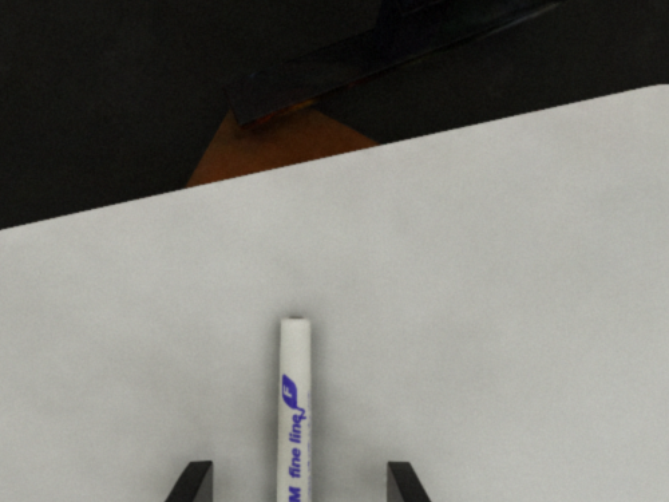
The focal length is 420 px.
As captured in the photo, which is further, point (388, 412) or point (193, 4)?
point (193, 4)

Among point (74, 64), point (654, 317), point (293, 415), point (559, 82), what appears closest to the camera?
point (293, 415)

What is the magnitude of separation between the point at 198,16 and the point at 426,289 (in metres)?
0.845

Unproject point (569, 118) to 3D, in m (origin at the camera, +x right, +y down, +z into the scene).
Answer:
(0.085, -0.048, 0.157)

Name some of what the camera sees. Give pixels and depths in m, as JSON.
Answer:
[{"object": "pen", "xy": [299, 388], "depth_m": 0.131}]

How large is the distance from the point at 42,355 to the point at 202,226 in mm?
69

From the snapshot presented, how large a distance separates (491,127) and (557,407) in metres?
0.100

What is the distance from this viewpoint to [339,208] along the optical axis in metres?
0.147

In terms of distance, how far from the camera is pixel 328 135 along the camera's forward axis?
793 millimetres

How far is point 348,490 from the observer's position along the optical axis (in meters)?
0.140

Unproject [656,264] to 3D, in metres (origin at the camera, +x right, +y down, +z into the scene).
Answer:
(0.113, 0.005, 0.156)

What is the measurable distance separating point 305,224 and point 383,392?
6.4cm

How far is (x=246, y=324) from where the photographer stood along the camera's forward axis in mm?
142

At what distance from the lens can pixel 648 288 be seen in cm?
15.5

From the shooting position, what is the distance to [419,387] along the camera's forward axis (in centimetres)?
14.5

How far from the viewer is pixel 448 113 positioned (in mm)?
818

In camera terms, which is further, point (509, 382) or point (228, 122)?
point (228, 122)

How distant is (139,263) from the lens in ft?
0.459
